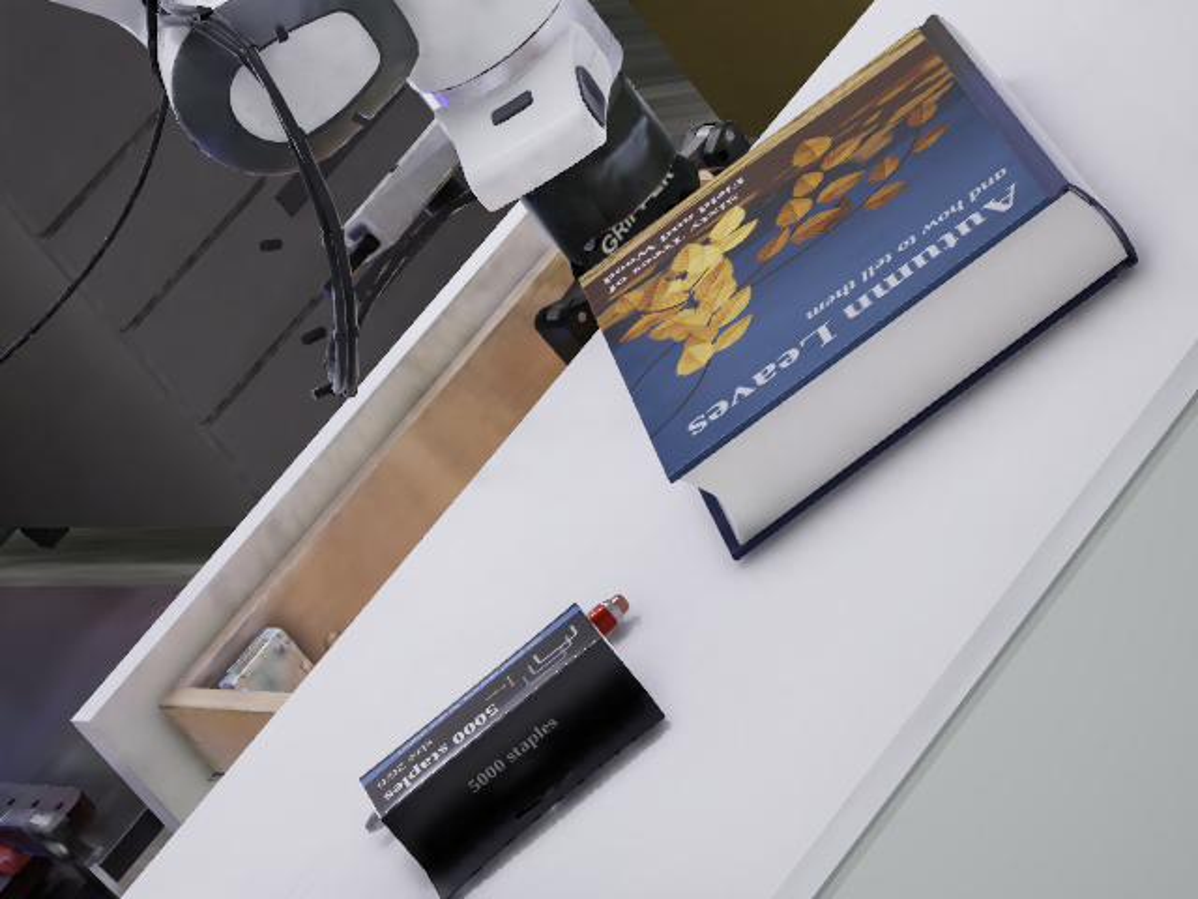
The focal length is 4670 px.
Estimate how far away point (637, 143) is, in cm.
214.2
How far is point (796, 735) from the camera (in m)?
1.679
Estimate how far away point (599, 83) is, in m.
2.109
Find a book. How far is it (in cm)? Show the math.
Location: (774, 379)
Edges: (646, 428), (1044, 131)
Span in pixels = sqrt((1044 - 646)^2 + (428 - 131)^2) = 497 px
Actual span ≈ 19.5 cm
Distance = focal length * actual span / span in pixels = 4670 * 19.5 / 497 = 183.2 cm
